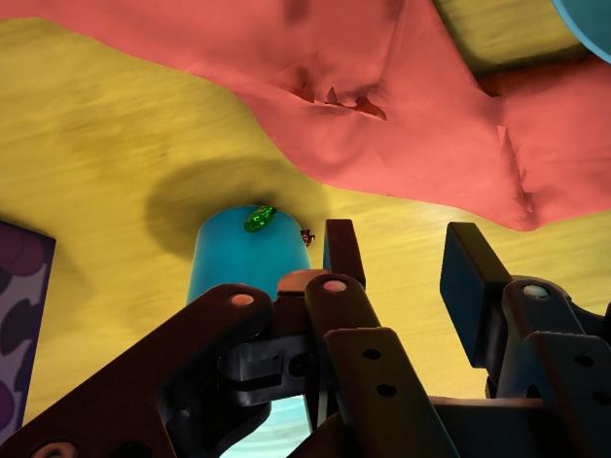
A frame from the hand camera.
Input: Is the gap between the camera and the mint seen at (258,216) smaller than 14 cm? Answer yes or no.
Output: no
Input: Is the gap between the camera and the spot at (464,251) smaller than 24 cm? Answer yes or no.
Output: yes
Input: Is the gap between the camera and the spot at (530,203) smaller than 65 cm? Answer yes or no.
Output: yes
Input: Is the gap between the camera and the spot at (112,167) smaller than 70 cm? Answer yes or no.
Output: yes
